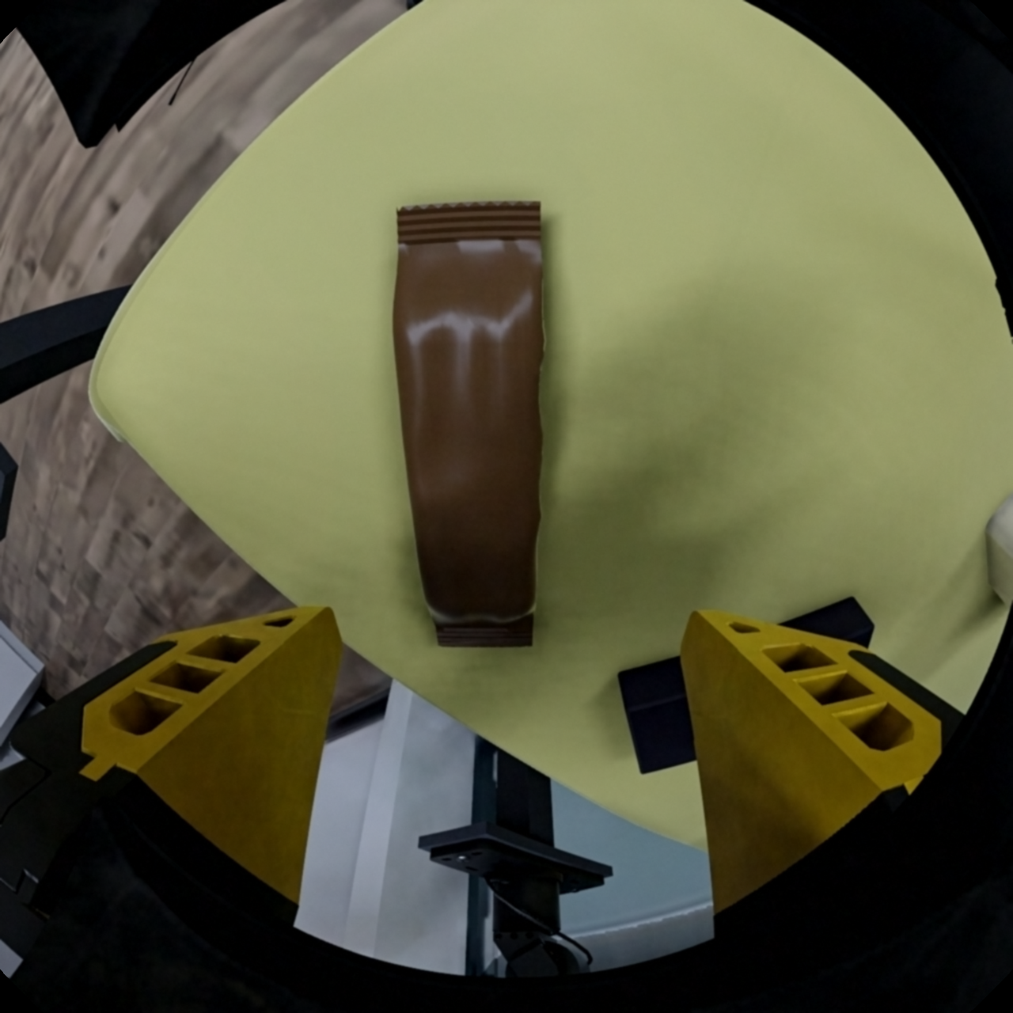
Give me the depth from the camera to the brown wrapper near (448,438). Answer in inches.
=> I'd say 5.3 in.
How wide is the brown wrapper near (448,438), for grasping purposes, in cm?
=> Close to 4.1 cm.
